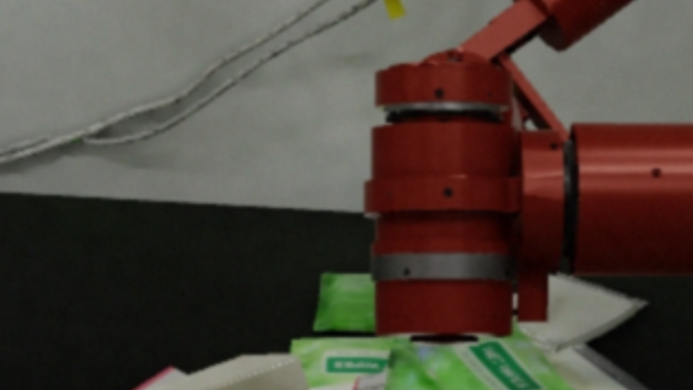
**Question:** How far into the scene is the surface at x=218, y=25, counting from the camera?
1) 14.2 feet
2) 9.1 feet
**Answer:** 2

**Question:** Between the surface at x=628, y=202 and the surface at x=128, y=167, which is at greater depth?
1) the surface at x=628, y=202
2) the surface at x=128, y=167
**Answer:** 2

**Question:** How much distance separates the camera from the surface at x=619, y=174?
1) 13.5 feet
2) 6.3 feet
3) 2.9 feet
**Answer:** 2

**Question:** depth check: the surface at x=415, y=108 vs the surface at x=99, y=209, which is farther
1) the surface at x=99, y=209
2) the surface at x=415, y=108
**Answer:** 1

